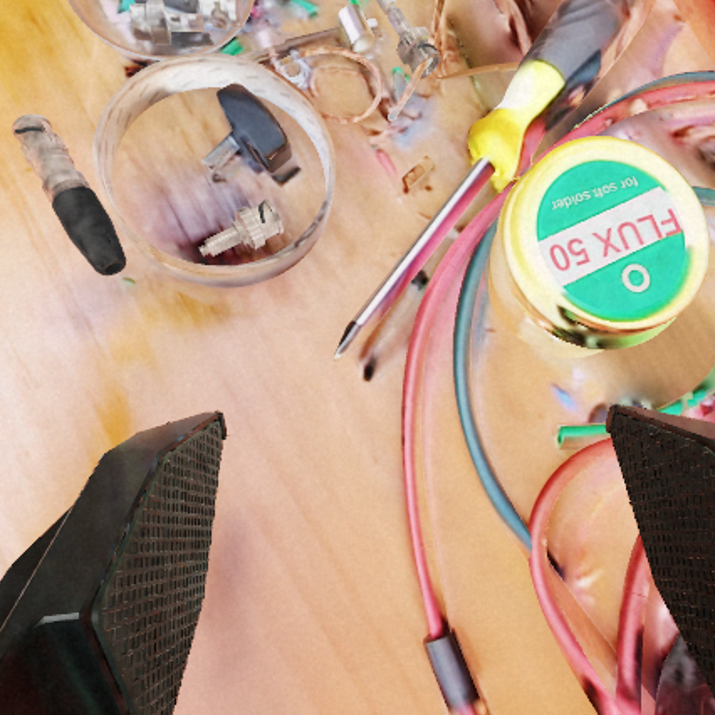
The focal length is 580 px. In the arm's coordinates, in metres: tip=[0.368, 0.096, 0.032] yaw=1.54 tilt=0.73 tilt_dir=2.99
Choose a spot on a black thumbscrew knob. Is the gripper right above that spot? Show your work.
Black thumbscrew knob: pixel (255, 143)
Where the gripper would land: (353, 462)
Offset right in the image ≈ -0.036 m
Offset up in the image ≈ 0.117 m
Image right, in the arm's axes = (cos(yaw), sin(yaw)) = (cos(1.54), sin(1.54)) = (0.031, 1.000)
Image up, in the arm's axes = (-sin(yaw), cos(yaw)) = (-1.000, 0.031)
Move = offset right * image right + offset up * image up = -0.036 * (0.031, 1.000) + 0.117 * (-1.000, 0.031) = (-0.118, -0.032) m
New position = tip + move = (0.368, 0.096) + (-0.118, -0.032) = (0.250, 0.064) m
Distance to move = sqrt((-0.118)^2 + (-0.032)^2) = 0.122 m
Lined up (within 0.02 m)? 0.122 >= 0.02, so no
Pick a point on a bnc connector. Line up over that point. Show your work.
Bnc connector: pixel (56, 168)
Where the gripper would land: (353, 462)
Offset right in the image ≈ -0.102 m
Offset up in the image ≈ 0.101 m
Image right, in the arm's axes = (cos(yaw), sin(yaw)) = (cos(1.54), sin(1.54)) = (0.031, 1.000)
Image up, in the arm's axes = (-sin(yaw), cos(yaw)) = (-1.000, 0.031)
Move = offset right * image right + offset up * image up = -0.102 * (0.031, 1.000) + 0.101 * (-1.000, 0.031) = (-0.104, -0.099) m
New position = tip + move = (0.368, 0.096) + (-0.104, -0.099) = (0.264, -0.003) m
Distance to move = sqrt((-0.104)^2 + (-0.099)^2) = 0.144 m
Lined up before moving (within 0.02 m)? 0.144 >= 0.02, so no
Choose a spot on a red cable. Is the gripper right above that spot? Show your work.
Red cable: pixel (448, 665)
Where the gripper would land: (353, 462)
Offset right in the image ≈ 0.031 m
Offset up in the image ≈ -0.070 m
Image right, in the arm's axes = (cos(yaw), sin(yaw)) = (cos(1.54), sin(1.54)) = (0.031, 1.000)
Image up, in the arm's axes = (-sin(yaw), cos(yaw)) = (-1.000, 0.031)
Move = offset right * image right + offset up * image up = 0.031 * (0.031, 1.000) + (-0.070) * (-1.000, 0.031) = (0.071, 0.029) m
New position = tip + move = (0.368, 0.096) + (0.071, 0.029) = (0.439, 0.125) m
Distance to move = sqrt(0.071^2 + 0.029^2) = 0.077 m
Lined up (within 0.02 m)? 0.077 >= 0.02, so no
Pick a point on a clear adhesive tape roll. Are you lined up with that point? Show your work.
Clear adhesive tape roll: pixel (168, 73)
Where the gripper would land: (353, 462)
Offset right in the image ≈ -0.066 m
Offset up in the image ≈ 0.140 m
Image right, in the arm's axes = (cos(yaw), sin(yaw)) = (cos(1.54), sin(1.54)) = (0.031, 1.000)
Image up, in the arm's axes = (-sin(yaw), cos(yaw)) = (-1.000, 0.031)
Move = offset right * image right + offset up * image up = -0.066 * (0.031, 1.000) + 0.140 * (-1.000, 0.031) = (-0.142, -0.062) m
New position = tip + move = (0.368, 0.096) + (-0.142, -0.062) = (0.226, 0.034) m
Distance to move = sqrt((-0.142)^2 + (-0.062)^2) = 0.155 m
Lined up (within 0.02 m)? 0.155 >= 0.02, so no
